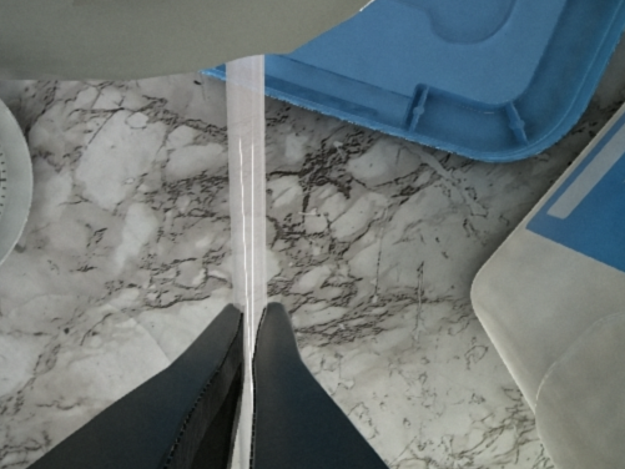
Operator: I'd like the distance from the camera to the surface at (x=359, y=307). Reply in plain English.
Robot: Roughly 9.6 inches from the viewpoint.
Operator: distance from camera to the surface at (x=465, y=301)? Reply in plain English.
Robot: Maybe 9.5 inches.
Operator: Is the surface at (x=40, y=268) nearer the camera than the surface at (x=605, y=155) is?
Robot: No
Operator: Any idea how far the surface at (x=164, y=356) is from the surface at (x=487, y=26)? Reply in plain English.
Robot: Best guess: 9.6 inches.
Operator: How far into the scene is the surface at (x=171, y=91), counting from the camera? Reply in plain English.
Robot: About 8.7 inches.
